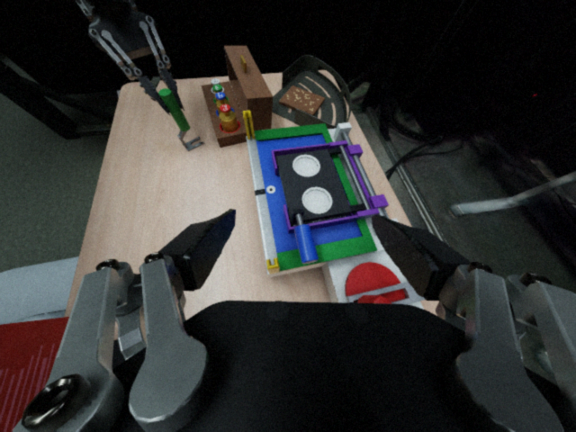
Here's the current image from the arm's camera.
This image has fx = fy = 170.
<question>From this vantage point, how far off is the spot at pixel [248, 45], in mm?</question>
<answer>Roughly 1021 mm</answer>
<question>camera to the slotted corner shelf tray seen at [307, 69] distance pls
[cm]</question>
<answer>Roughly 53.8 cm</answer>
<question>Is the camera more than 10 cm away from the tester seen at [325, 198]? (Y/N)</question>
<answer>Y</answer>
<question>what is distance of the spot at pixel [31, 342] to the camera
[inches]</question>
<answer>Roughly 7.1 in</answer>
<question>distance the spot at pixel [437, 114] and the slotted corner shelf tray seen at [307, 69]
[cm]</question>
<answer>Roughly 112.1 cm</answer>
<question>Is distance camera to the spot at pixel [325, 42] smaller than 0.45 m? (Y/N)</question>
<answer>N</answer>
